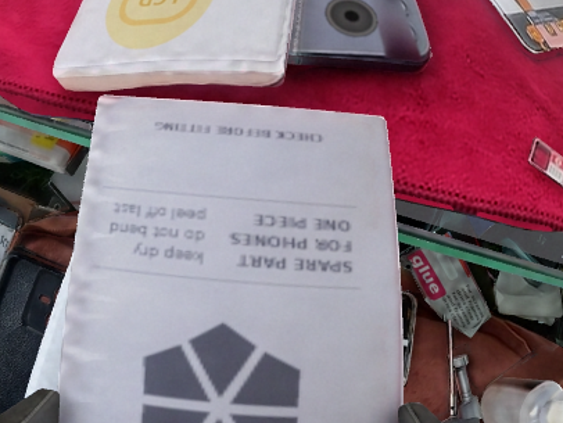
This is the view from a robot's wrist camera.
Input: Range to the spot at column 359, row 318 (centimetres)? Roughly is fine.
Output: Approximately 10 cm
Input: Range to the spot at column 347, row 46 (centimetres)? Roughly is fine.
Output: Approximately 17 cm
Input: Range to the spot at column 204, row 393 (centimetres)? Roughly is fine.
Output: Approximately 9 cm
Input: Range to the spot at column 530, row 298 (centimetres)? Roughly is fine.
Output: Approximately 37 cm
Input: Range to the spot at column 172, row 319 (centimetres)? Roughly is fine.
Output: Approximately 10 cm
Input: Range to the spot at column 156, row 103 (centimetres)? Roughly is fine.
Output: Approximately 11 cm
